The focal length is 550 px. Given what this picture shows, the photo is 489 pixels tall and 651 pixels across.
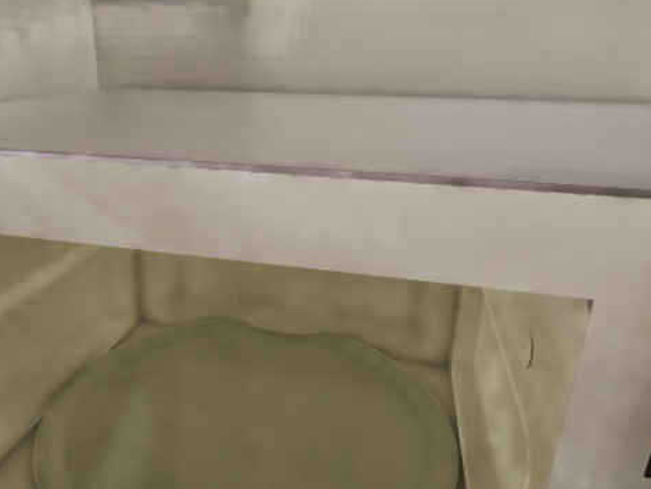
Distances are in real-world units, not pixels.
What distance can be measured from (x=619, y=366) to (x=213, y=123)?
20.9 cm

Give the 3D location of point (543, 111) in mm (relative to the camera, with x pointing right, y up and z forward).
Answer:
(140, 88, 400)

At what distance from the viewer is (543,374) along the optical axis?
235 millimetres

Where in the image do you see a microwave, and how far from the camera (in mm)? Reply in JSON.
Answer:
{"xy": [281, 467], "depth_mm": 364}

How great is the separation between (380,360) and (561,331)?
29.1 centimetres

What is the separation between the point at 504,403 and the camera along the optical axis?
33.9 cm

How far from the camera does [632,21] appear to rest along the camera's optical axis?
1.511 ft

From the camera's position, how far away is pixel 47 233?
208 millimetres

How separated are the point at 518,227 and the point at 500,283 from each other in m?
0.02

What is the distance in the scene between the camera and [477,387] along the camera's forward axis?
1.407 ft

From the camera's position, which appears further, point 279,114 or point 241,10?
point 241,10

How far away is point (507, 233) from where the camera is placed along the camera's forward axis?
0.19 m

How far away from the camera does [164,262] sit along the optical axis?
0.54 m

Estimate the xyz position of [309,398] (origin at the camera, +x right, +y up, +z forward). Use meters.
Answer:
(-0.017, -0.124, 0.441)

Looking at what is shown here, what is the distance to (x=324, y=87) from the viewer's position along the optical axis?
1.657 ft

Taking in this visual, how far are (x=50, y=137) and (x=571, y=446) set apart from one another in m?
0.24
